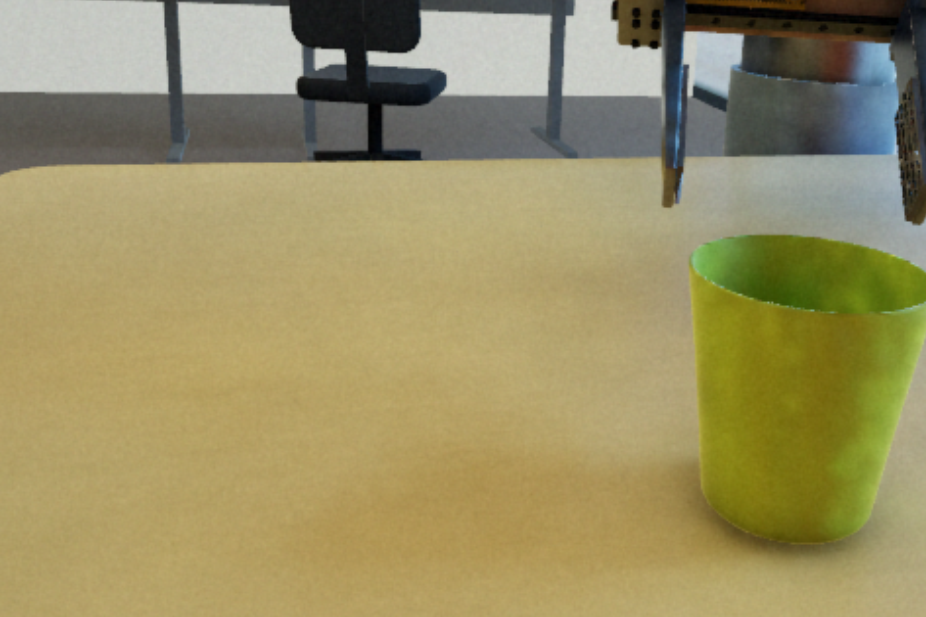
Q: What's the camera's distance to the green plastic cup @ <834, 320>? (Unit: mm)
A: 261 mm
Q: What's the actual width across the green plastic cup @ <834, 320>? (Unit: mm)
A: 62 mm
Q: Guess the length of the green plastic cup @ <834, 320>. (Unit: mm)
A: 101 mm
